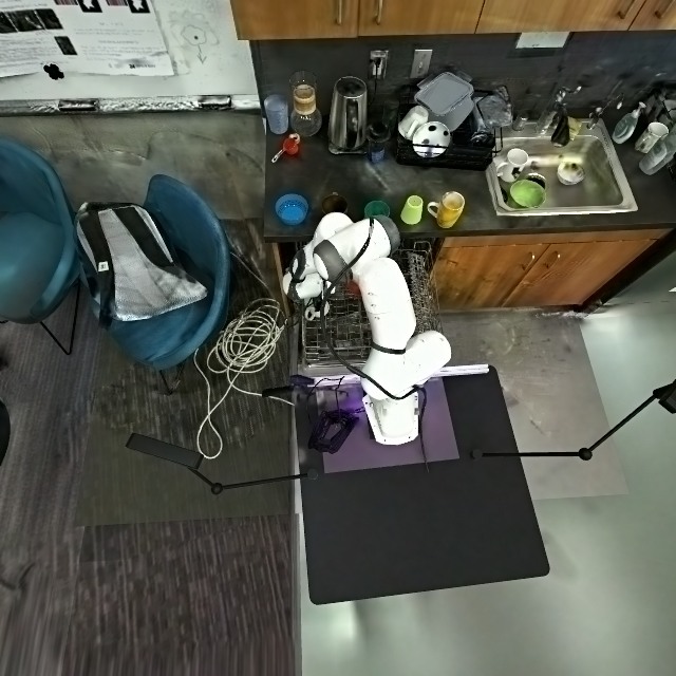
[INFO] the cabinet door at (568, 262) camera range (feet): 6
[INFO] which nearer the spot at (166, 415) vs the spot at (561, 190): spot at (561, 190)
[INFO] the stained white bowl at (567, 171) distance from viewpoint (feet): 6
[INFO] estimated 3D distance, the spot at (561, 190) to the backpack at (153, 275) (feet): 6
[INFO] camera-to-backpack at (153, 275) distance (feet): 6
[INFO] true distance the spot at (387, 307) to the cabinet door at (568, 262) (feet): 4
[INFO] the spot at (57, 138) distance to camera (feet): 7
[INFO] far object the spot at (78, 595) vs the spot at (387, 307): spot at (78, 595)
